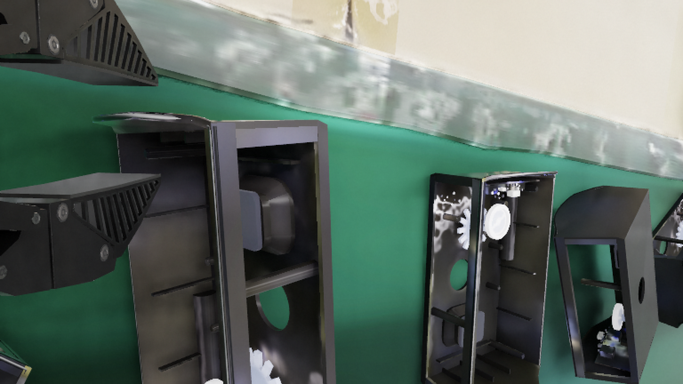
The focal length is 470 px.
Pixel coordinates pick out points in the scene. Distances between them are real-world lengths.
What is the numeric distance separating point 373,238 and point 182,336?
0.157 metres

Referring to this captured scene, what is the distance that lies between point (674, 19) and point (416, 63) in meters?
0.504

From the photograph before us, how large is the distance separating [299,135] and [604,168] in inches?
20.89

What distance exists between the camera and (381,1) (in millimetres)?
337

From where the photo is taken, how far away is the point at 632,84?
0.591 metres

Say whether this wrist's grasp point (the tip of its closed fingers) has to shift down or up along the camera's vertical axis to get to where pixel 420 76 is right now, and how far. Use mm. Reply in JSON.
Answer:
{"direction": "up", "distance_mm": 65}

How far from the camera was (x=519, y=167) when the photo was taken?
1.573ft

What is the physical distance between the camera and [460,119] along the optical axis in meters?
0.406

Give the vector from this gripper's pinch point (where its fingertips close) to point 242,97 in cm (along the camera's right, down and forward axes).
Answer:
(2.8, -3.3, 9.4)

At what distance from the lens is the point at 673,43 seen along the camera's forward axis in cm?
65.1

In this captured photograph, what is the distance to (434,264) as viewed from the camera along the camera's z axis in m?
0.412

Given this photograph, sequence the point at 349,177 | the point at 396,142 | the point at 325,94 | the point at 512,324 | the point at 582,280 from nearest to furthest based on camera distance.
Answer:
the point at 325,94
the point at 349,177
the point at 396,142
the point at 512,324
the point at 582,280

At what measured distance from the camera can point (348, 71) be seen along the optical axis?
1.081ft

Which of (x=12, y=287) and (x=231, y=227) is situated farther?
(x=231, y=227)

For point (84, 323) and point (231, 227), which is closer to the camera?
point (231, 227)

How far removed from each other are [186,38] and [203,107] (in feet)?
0.128

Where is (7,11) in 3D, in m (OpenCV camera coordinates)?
(-0.078, -0.042, 0.109)

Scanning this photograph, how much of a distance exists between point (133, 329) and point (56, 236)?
0.159 meters

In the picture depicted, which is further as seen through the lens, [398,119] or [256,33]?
[398,119]

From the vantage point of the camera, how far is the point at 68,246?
13.6 cm

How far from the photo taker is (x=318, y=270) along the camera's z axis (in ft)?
0.702

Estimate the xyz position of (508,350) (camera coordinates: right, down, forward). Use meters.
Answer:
(0.161, 0.154, 0.456)

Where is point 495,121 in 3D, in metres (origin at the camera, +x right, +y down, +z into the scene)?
(0.143, -0.065, 0.436)

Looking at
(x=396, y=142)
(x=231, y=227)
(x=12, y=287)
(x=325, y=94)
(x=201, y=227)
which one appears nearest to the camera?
(x=12, y=287)

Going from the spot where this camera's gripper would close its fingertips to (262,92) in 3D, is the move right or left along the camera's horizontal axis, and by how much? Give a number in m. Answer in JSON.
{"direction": "right", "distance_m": 0.041}

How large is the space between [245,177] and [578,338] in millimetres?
459

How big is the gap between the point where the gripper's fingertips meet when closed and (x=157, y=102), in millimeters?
70
